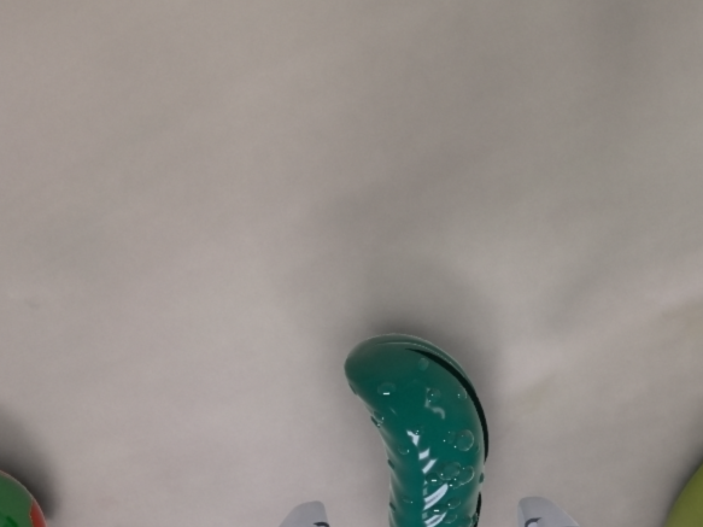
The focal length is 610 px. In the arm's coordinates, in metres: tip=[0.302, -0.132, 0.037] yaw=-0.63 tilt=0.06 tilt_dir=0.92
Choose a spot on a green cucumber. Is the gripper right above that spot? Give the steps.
Green cucumber: pixel (435, 392)
Where the gripper would land: (449, 490)
Offset right in the image ≈ -0.004 m
Offset up in the image ≈ 0.022 m
Image right, in the arm's axes = (cos(yaw), sin(yaw)) = (cos(-0.63), sin(-0.63)) = (0.808, -0.589)
Image up, in the arm's axes = (-sin(yaw), cos(yaw)) = (0.589, 0.808)
Move = offset right × image right + offset up × image up = -0.004 × (0.808, -0.589) + 0.022 × (0.589, 0.808) = (0.010, 0.020) m
Target = tip + move = (0.302, -0.132) + (0.010, 0.020) = (0.312, -0.112) m
Distance to move = √(0.010² + 0.020²) = 0.022 m
Lined up (within 0.02 m)? 0.022 ≥ 0.02, so no
